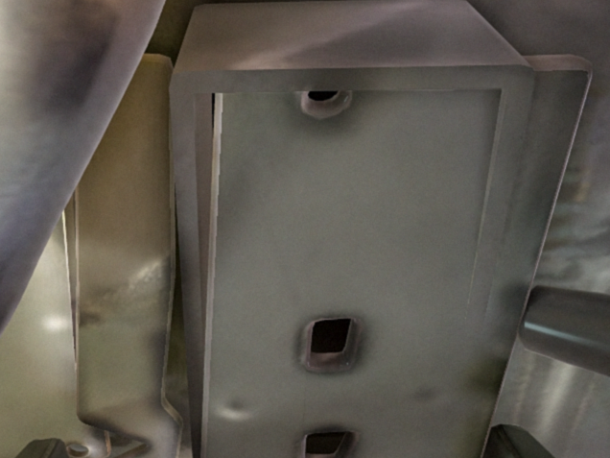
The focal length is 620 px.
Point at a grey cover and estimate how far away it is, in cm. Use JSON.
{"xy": [426, 83], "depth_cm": 5.4}
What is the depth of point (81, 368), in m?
0.094
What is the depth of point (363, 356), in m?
0.073
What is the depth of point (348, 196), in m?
0.061
